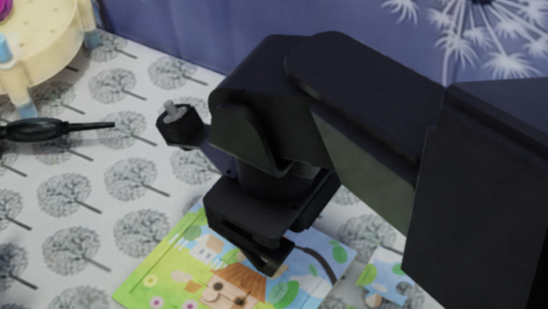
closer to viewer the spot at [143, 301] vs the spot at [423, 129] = the spot at [423, 129]
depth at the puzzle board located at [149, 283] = 0.670m
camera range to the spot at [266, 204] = 0.570m
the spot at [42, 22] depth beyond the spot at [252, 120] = 0.302m
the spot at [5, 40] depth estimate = 0.723m
